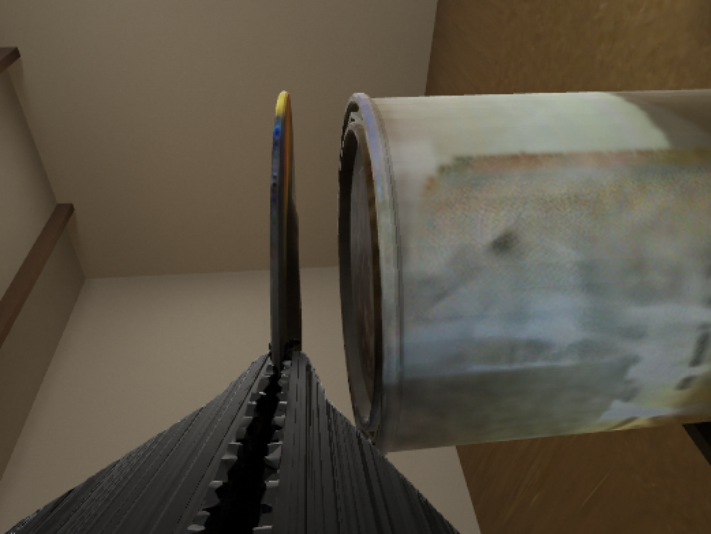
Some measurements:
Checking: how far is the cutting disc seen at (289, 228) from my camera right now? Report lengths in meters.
It's 0.136 m away.
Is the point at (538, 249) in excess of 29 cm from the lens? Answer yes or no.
No
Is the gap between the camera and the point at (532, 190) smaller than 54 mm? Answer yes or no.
No
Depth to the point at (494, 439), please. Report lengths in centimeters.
I'd estimate 14.4 cm.
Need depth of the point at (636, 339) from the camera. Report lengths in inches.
Around 4.9 in.
